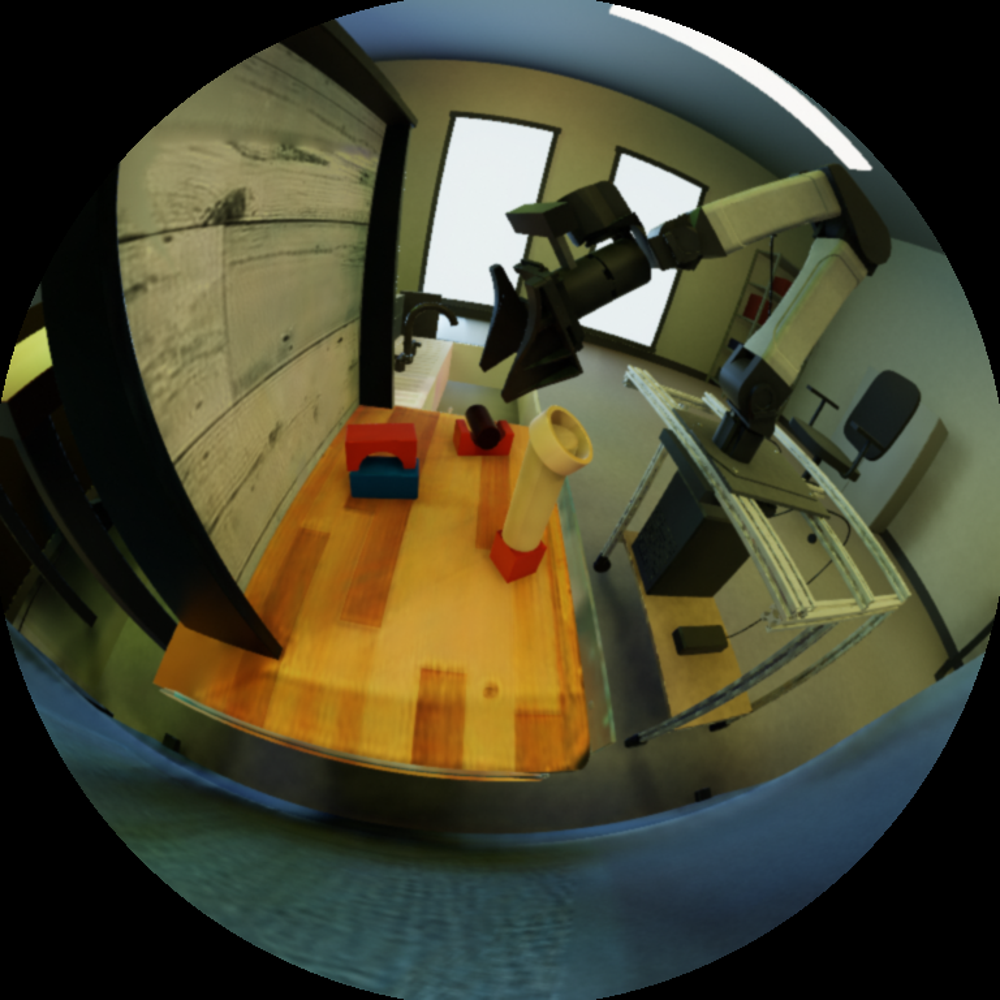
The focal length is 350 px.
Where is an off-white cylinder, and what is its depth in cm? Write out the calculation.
Pixel: (522, 525)
Endpoints: (514, 492), (554, 503)
Apparent size = √((554 − 514)² + (503 − 492)²) = 41 px
True size ≈ 2.7 cm
Depth = focal length × true size ÷ apparent size = 350 × 2.7 ÷ 41 = 23.0 cm
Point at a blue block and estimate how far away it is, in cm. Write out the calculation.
Pixel: (387, 477)
Endpoints: (383, 498), (384, 457)
Apparent size = √((384 − 383)² + (498 − 457)²) = 41 px
True size ≈ 3.7 cm
Depth = focal length × true size ÷ apparent size = 350 × 3.7 ÷ 41 = 31.6 cm
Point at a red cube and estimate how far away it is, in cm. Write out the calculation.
Pixel: (513, 561)
Endpoints: (491, 553), (538, 565)
Apparent size = √((538 − 491)² + (565 − 553)²) = 49 px
True size ≈ 3.8 cm
Depth = focal length × true size ÷ apparent size = 350 × 3.8 ÷ 49 = 27.1 cm
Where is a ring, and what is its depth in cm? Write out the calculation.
Pixel: (550, 448)
Endpoints: (541, 412), (579, 469)
Apparent size = √((579 − 541)² + (469 − 412)²) = 69 px
True size ≈ 3.8 cm
Depth = focal length × true size ÷ apparent size = 350 × 3.8 ÷ 69 = 19.3 cm
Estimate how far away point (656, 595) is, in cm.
74.9
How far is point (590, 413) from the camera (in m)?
1.89
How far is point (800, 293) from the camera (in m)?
0.24
